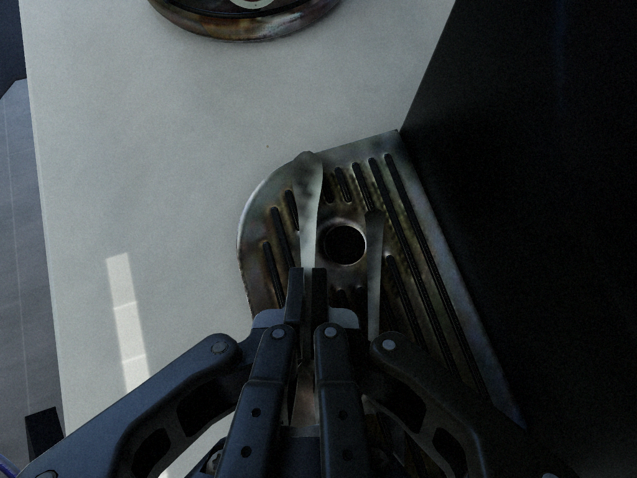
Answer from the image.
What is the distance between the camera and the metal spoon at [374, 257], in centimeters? Approx. 16.4 cm.
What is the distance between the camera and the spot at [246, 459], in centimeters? Approx. 6.7 cm.
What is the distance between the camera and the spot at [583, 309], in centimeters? Approx. 9.6 cm.
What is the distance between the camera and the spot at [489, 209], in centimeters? Approx. 12.6 cm.
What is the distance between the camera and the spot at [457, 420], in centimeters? Approx. 7.9 cm.
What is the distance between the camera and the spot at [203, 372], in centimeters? Approx. 9.1 cm.
